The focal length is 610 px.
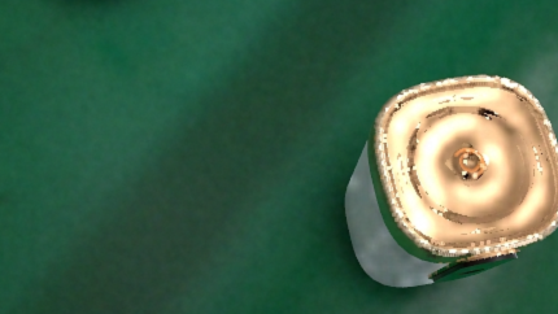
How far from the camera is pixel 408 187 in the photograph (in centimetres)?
15.9

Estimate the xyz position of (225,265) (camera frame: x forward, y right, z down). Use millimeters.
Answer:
(225, -20, 40)

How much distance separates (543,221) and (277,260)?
10.1cm

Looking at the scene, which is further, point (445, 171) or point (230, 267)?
point (230, 267)

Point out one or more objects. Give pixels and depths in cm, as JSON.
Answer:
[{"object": "canister", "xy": [456, 188], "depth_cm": 16.1}]

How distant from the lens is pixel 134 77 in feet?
0.818

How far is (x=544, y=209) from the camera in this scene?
0.516ft

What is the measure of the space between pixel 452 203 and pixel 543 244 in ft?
0.297

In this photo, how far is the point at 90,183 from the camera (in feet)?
0.771

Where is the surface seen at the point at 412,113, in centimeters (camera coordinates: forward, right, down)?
(16.5, 3.6, -1.2)

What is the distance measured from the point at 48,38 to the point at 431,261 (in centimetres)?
18.3

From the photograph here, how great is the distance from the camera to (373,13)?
0.259 metres

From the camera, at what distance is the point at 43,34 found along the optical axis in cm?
25.5

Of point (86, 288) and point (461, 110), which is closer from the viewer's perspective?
point (461, 110)

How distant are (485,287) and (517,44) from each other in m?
0.103

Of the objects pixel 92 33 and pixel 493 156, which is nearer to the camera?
pixel 493 156

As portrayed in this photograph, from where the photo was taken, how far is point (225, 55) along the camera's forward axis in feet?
0.829

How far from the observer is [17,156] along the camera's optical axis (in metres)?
0.238
